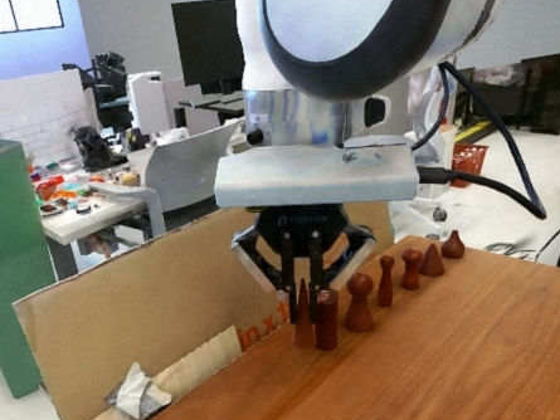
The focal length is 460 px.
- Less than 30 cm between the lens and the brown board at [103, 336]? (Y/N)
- N
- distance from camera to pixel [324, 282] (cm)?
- 44.8 cm
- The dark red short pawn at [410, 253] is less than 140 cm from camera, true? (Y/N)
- Y
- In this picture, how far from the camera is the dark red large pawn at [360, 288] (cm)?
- 55.2 cm
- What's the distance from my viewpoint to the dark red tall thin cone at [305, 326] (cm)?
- 46.2 cm
